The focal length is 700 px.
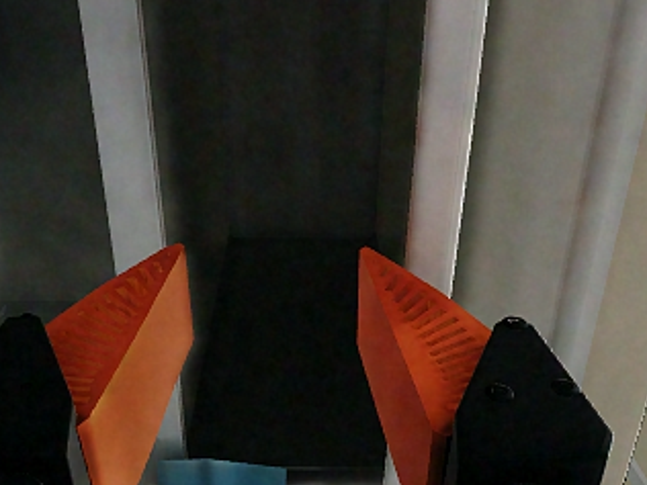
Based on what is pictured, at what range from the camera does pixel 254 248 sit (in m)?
0.533

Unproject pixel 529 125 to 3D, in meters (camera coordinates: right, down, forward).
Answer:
(0.060, -0.034, 0.207)

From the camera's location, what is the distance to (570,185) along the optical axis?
17.6 cm

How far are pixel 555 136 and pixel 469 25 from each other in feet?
0.185

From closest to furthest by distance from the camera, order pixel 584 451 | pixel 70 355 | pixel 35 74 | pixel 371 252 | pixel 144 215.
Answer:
pixel 584 451, pixel 70 355, pixel 371 252, pixel 144 215, pixel 35 74

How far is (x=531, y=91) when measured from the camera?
20.6cm

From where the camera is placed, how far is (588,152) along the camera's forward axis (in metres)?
0.166

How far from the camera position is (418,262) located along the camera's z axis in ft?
0.556

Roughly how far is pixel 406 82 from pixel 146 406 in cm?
30.6

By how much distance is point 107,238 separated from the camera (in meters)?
0.556

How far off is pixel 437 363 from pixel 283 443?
24.3cm

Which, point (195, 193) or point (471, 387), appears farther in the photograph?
point (195, 193)

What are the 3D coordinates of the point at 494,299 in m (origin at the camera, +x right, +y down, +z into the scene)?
(0.058, 0.020, 0.242)

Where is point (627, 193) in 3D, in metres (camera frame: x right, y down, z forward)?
(0.071, -0.011, 0.167)

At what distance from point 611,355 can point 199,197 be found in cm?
24.6

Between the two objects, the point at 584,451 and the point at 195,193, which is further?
the point at 195,193

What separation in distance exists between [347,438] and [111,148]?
0.183 meters

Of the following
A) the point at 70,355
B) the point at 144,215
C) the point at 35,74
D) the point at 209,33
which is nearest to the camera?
the point at 70,355

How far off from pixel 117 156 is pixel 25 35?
28.6 centimetres

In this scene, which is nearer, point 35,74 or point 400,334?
point 400,334

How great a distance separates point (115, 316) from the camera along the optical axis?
0.128 meters

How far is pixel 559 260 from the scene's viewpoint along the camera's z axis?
0.182 m

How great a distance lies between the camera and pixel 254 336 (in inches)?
16.75
